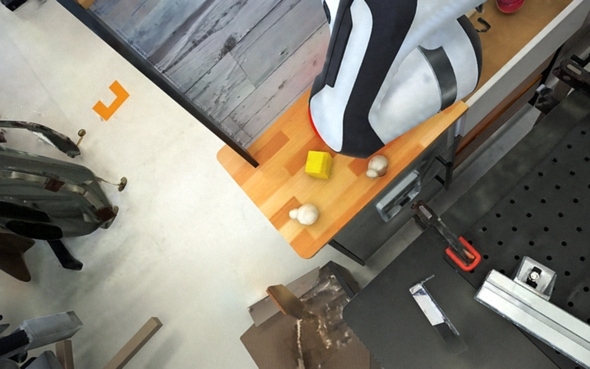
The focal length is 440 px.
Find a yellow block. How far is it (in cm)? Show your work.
Location: (321, 162)
Endpoints: (316, 178), (321, 151)
Apparent size = sqrt((321 - 316)**2 + (178 - 151)**2) = 27 px
Actual size ~ 5.1 cm
Depth = focal length * actual size / apparent size = 440 * 5.1 / 27 = 83.1 cm
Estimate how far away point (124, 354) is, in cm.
131.2
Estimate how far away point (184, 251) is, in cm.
146.7
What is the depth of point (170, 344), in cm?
139.3
